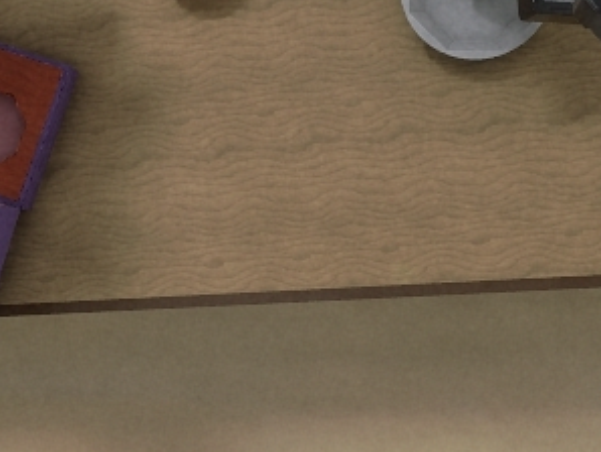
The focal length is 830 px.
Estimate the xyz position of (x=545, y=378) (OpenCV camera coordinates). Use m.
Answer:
(0.254, 0.158, 0.846)

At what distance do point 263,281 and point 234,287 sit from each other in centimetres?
2.1

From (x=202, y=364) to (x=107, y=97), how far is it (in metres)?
0.367

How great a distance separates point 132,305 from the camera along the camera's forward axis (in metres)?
0.610

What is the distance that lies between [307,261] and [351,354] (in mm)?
305

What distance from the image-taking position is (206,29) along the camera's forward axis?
62.0 centimetres

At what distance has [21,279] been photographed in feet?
2.046

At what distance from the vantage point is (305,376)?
88.0 centimetres

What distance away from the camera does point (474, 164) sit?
58.4 cm

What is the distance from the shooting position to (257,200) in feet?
1.981

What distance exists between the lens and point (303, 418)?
87.7 cm

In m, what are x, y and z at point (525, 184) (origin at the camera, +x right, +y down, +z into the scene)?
(0.158, -0.029, 0.578)

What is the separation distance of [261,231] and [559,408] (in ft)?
1.386

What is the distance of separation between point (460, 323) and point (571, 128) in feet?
1.092

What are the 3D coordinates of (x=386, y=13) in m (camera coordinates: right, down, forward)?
(0.062, -0.152, 0.602)

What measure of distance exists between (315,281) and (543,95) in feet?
0.678

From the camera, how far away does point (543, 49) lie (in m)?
0.584

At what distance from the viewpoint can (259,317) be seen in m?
0.892
